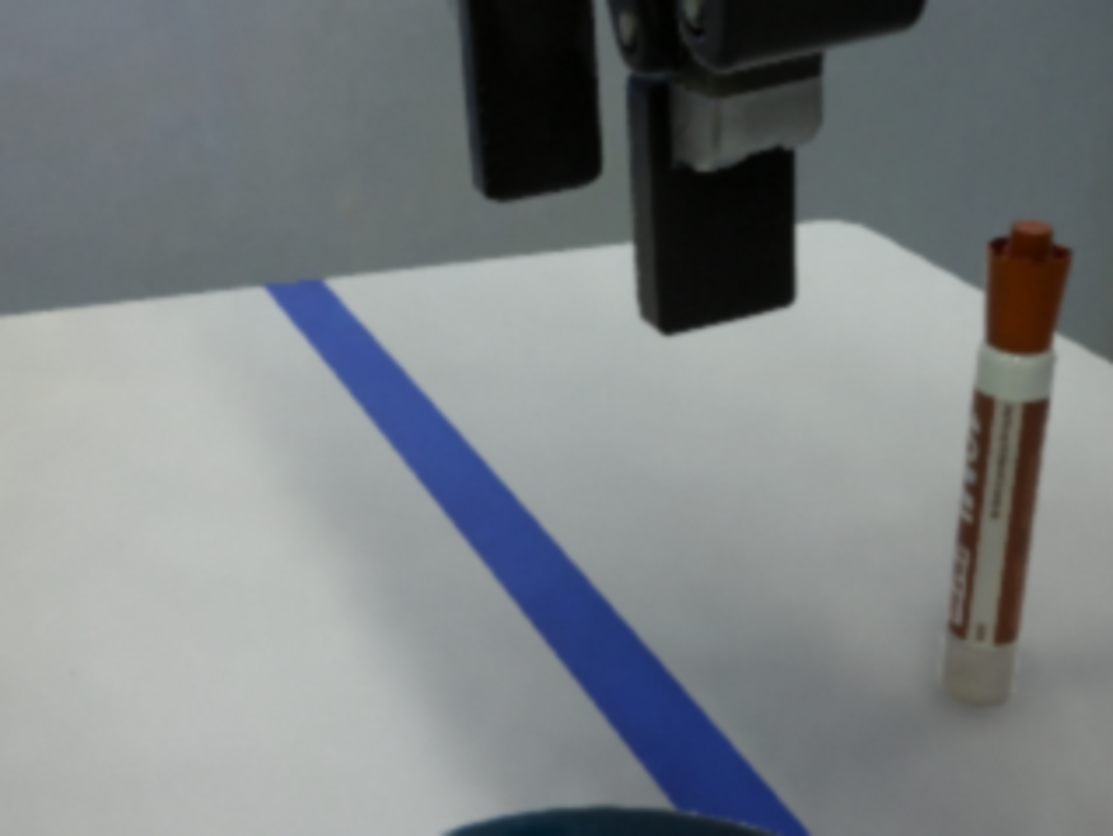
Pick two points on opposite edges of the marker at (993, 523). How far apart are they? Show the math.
True span ≈ 1.6 cm
Endpoints: (959, 519), (1032, 529)
Span in pixels = √((1032 - 959)² + (529 - 519)²) = 74 px
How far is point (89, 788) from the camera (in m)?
0.449
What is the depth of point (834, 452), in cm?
61.2
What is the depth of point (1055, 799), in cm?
43.9
